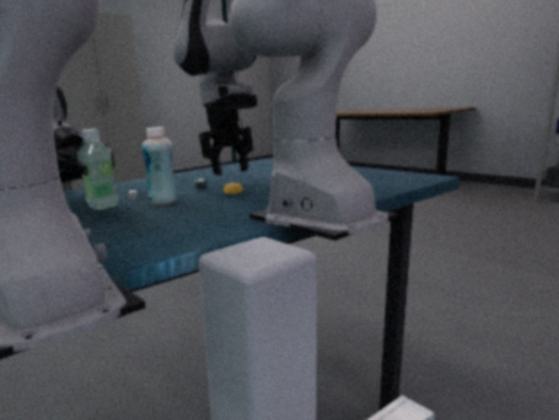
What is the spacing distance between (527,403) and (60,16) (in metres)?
1.650

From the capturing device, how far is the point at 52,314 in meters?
0.413

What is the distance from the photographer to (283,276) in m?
0.531

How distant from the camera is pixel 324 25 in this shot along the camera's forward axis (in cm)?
73.9

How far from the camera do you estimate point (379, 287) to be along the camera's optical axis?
2.335m

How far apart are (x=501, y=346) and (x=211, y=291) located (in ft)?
5.269

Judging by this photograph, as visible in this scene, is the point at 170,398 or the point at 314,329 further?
the point at 170,398

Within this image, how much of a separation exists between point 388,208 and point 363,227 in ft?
0.899

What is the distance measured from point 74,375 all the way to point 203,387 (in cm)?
51.1

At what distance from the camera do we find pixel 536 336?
187.6 centimetres

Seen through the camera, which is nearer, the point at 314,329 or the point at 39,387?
the point at 314,329

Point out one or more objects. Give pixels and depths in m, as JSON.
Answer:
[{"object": "clear bottle", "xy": [98, 183], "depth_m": 0.858}]

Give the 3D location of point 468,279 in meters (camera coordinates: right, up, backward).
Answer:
(0.947, -0.377, -2.422)

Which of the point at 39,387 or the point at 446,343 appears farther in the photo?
the point at 446,343

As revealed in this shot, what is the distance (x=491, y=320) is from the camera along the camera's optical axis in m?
2.000

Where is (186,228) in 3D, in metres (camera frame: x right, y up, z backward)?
(-0.174, -0.038, -0.788)

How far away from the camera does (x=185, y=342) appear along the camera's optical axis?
1.790 m

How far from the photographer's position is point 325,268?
2592 millimetres
